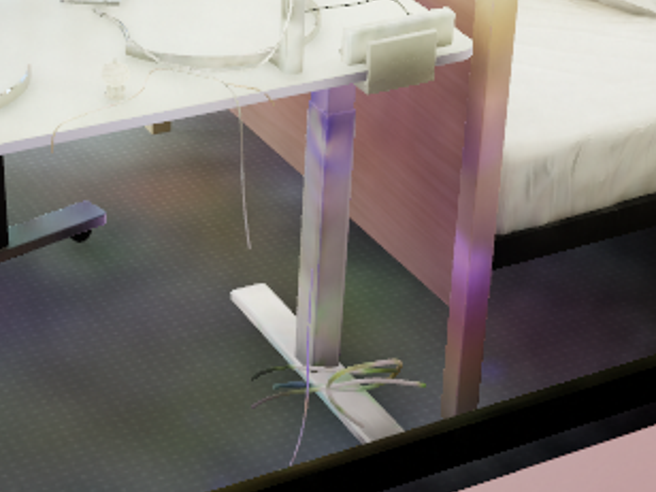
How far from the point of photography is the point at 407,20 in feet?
10.104

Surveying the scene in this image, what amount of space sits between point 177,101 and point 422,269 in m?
0.954

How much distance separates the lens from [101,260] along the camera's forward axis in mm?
4256

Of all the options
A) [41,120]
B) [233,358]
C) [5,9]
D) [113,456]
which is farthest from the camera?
[233,358]

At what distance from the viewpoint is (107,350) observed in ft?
12.862

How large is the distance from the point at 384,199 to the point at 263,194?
0.840m

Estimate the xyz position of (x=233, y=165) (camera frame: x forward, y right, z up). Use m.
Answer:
(4.718, -0.258, 0.220)

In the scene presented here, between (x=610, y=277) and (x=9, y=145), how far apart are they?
194.1 centimetres

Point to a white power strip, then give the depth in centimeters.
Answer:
(388, 64), 308.1 centimeters

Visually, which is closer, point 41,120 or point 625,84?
point 41,120

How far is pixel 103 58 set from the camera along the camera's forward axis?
120.73 inches

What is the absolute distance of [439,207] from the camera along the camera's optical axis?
11.781 ft

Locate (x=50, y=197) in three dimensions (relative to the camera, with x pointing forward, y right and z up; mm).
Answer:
(4524, -726, 128)

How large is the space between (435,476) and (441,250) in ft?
1.536

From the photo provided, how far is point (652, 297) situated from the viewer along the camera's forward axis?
421.1 centimetres

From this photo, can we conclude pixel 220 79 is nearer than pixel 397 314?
Yes

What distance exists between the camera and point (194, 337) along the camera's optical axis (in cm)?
397.9

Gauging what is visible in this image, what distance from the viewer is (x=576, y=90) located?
12.133ft
